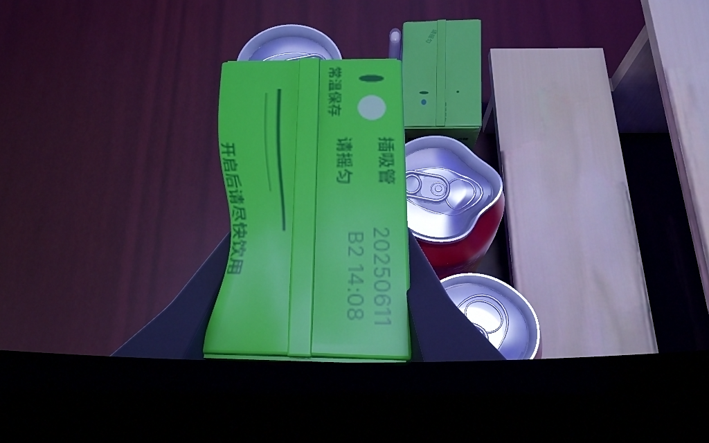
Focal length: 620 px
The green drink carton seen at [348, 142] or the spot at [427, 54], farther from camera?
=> the spot at [427, 54]
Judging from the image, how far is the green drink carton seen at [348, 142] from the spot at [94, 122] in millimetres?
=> 361 millimeters
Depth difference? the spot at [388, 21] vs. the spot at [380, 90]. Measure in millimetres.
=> 336 millimeters
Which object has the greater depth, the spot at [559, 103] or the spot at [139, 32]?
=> the spot at [139, 32]
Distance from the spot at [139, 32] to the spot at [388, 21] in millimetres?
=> 185 millimeters
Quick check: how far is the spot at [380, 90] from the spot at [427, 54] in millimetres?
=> 208 millimeters
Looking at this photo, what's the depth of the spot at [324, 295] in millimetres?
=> 114 millimeters
